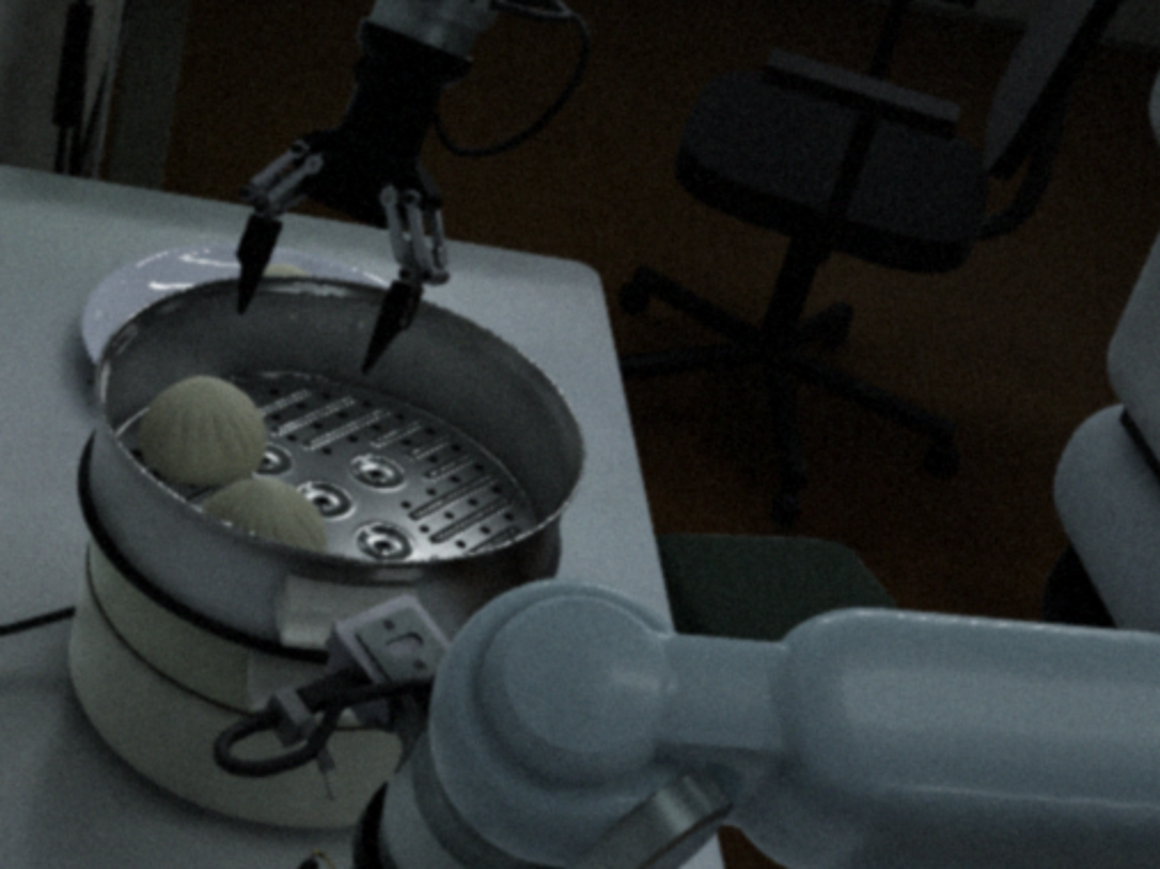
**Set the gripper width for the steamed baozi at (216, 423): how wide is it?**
~76 mm.

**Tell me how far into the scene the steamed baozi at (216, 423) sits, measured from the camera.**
~1148 mm.

